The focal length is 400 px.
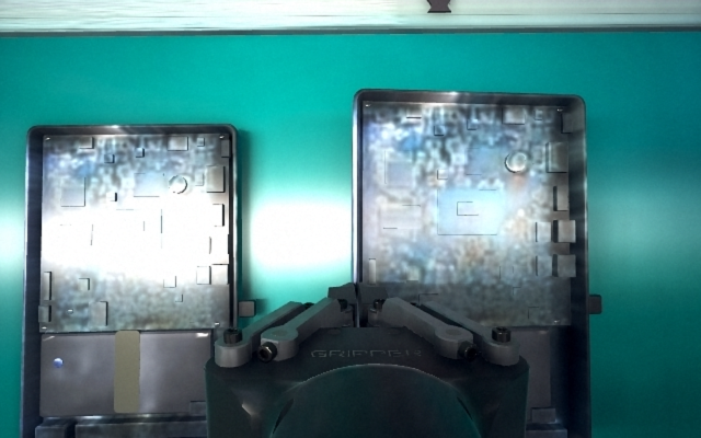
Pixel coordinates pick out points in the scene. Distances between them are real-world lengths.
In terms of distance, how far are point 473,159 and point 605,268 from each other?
5.55 inches

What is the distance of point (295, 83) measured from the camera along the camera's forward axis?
0.289 m

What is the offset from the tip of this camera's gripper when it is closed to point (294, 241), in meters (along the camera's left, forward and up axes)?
(0.042, 0.052, 0.022)

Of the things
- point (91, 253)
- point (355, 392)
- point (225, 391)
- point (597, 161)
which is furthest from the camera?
point (597, 161)

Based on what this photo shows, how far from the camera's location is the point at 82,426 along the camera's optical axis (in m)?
0.262

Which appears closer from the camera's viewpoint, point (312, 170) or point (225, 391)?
point (225, 391)

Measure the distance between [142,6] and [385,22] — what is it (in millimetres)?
172

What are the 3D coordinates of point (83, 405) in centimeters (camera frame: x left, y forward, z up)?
(17.5, 26.3, -12.2)

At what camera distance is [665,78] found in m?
0.297

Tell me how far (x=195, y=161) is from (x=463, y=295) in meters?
0.195

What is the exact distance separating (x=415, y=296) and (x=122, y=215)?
200mm

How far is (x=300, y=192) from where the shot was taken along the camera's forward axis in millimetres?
286

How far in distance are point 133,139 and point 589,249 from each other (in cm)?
33.0

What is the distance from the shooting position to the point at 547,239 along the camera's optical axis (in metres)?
0.238

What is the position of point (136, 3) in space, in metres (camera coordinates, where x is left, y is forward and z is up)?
(0.151, 0.284, 0.152)

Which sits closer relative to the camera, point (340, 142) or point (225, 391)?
point (225, 391)

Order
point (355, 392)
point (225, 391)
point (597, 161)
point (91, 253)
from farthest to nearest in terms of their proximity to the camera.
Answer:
point (597, 161) → point (91, 253) → point (225, 391) → point (355, 392)

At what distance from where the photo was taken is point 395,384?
80mm

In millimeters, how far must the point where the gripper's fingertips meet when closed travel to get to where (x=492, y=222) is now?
89

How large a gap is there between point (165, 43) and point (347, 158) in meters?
0.154

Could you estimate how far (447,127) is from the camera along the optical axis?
0.238 metres

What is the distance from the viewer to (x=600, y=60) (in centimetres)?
29.7

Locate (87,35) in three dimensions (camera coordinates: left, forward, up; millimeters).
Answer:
(189, 288, 131)

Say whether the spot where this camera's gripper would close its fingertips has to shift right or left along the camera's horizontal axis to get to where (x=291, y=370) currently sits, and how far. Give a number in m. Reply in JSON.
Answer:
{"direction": "left", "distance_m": 0.018}

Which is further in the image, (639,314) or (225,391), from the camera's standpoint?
(639,314)

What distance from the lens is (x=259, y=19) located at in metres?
0.286

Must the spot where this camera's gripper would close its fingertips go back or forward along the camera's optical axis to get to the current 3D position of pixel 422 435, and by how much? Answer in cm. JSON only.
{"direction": "back", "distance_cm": 16.6}
